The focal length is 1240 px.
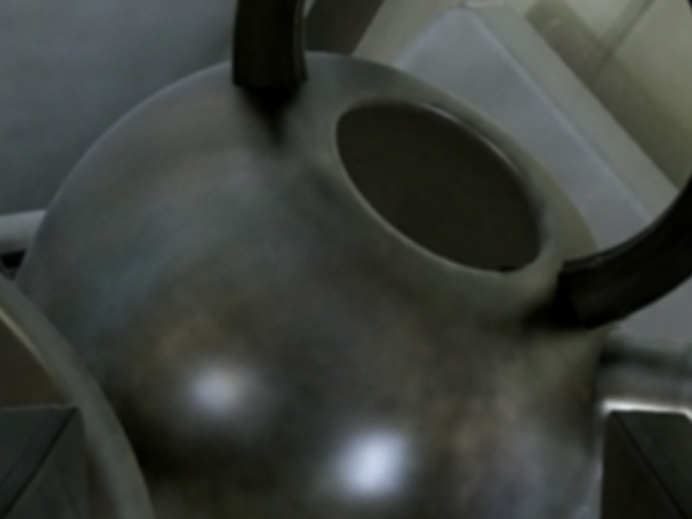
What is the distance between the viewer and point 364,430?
0.30 meters

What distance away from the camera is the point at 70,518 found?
0.10 metres

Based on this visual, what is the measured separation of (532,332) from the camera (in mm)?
320

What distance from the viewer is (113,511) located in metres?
0.23

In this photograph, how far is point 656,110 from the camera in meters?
0.58

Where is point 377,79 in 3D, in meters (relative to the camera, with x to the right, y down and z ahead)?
(0.009, -0.052, 0.362)

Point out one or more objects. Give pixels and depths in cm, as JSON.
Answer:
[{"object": "silver kettle", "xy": [306, 323], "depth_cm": 29.7}]

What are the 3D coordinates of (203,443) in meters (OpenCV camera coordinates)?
(-0.035, 0.045, 0.300)

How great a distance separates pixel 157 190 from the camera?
0.32m

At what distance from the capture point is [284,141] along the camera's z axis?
1.060 ft

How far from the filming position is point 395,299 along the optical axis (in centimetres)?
30.3
